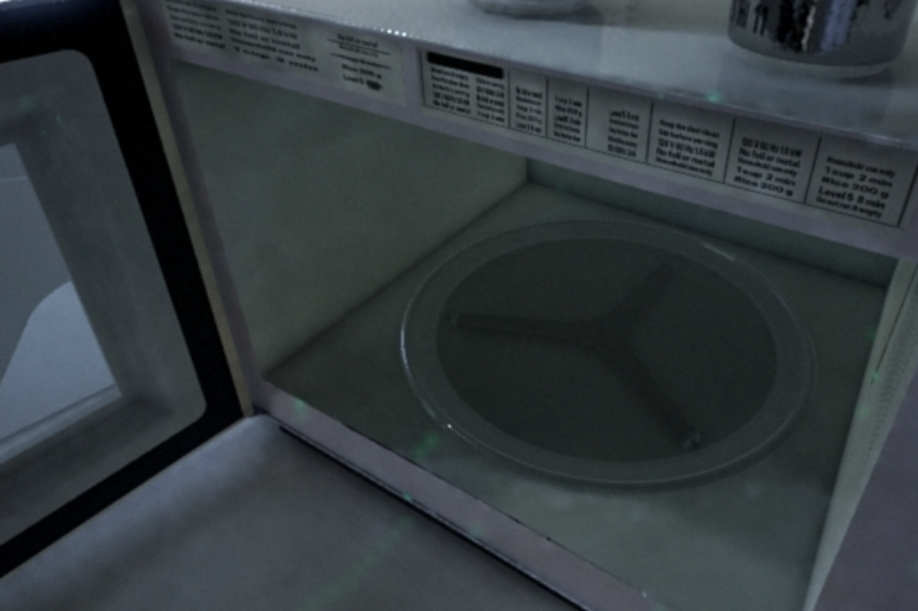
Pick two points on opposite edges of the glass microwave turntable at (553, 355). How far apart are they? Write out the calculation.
Real size: about 29.2 cm
Edges: (400, 355), (815, 355)
Apparent size = 815 - 400 = 415 px
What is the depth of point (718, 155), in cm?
20.0
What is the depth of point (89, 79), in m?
0.313
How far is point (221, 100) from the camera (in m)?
0.363
